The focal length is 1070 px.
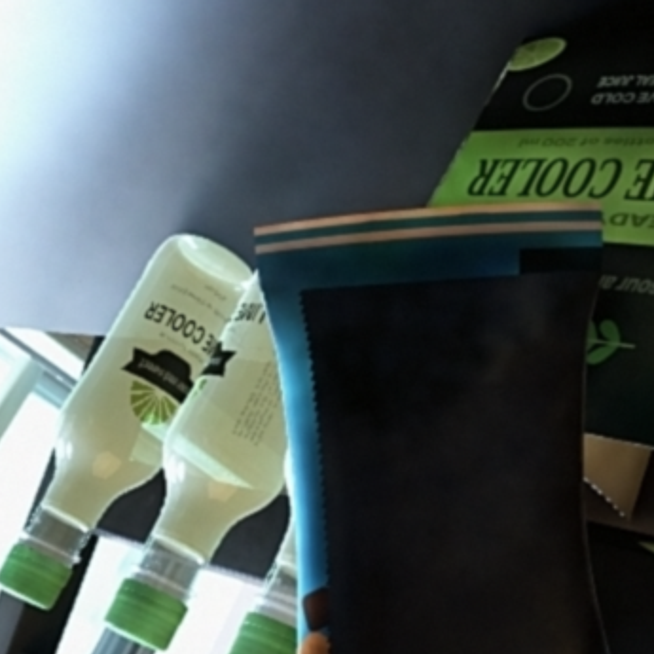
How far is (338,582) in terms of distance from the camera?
0.474 ft

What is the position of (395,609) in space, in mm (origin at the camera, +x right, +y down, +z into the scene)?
(9, 37, 142)

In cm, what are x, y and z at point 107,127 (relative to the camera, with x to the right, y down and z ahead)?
(-8.6, -7.9, 43.4)

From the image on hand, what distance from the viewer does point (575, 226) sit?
15.5 centimetres

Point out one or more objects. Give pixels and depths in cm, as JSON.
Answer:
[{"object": "snack wrapper", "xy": [471, 531], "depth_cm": 14.2}]

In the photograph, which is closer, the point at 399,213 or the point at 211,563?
the point at 399,213

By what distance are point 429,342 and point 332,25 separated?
188 millimetres

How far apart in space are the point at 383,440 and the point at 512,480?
0.02 meters

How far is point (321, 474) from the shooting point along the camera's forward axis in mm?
148

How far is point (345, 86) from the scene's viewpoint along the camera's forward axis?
337 mm

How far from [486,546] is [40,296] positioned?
21.95 inches

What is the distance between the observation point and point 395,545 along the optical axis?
144 millimetres

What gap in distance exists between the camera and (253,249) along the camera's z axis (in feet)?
1.55

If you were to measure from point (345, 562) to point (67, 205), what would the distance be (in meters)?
0.41

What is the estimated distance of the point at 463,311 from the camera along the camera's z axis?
0.498 feet

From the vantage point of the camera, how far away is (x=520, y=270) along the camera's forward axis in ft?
0.51
